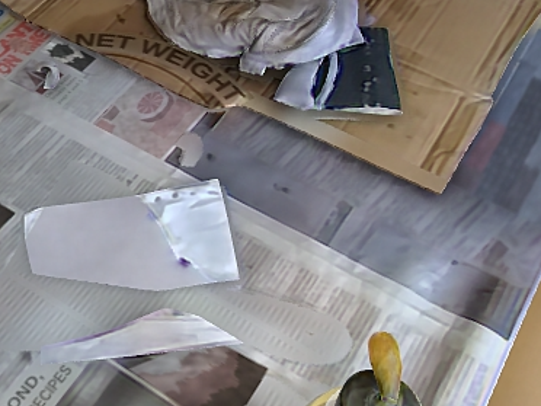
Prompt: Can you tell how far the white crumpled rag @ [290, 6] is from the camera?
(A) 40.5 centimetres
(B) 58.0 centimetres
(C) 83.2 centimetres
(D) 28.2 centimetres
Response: B

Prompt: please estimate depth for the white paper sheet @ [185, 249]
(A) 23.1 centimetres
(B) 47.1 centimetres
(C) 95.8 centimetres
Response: B

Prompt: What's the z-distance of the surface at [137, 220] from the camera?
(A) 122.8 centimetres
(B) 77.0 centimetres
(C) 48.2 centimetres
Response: C

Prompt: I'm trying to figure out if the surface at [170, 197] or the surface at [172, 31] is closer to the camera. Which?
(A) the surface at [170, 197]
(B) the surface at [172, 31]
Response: A

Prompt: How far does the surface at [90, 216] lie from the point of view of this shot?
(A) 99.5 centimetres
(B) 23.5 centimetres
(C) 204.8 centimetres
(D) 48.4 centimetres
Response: D

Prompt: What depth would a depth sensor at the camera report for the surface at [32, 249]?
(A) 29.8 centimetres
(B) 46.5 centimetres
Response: B

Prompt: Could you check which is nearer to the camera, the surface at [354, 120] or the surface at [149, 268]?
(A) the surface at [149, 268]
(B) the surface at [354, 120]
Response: A

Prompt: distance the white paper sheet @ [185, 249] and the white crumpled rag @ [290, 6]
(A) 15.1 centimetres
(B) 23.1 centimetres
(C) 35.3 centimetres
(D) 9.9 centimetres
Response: B

